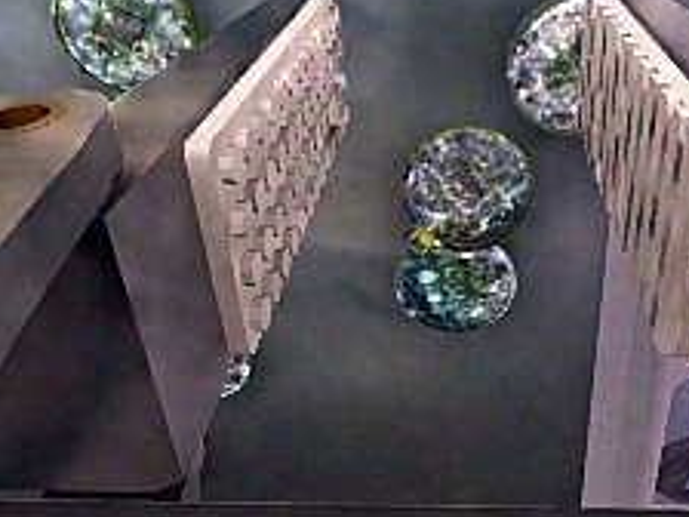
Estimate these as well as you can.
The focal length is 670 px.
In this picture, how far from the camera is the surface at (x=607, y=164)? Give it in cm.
Maybe 7.9 cm.
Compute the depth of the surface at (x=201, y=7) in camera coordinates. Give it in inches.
Maybe 5.3 in.
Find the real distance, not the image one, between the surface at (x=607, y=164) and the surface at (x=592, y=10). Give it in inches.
Around 0.9 in, point to point.
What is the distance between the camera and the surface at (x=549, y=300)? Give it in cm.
Roughly 16.1 cm.
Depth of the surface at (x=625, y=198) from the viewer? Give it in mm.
69 mm.
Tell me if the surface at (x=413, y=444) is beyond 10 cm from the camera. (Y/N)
Y
